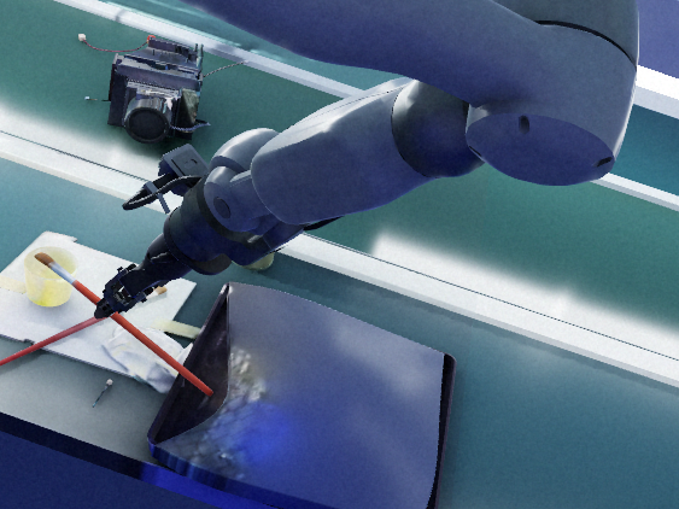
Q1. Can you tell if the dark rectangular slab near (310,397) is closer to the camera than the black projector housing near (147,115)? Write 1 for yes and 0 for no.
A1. 1

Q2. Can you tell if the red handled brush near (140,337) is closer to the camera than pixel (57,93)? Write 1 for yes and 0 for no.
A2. 1

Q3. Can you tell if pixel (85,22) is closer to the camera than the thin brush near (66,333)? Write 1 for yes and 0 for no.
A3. 0

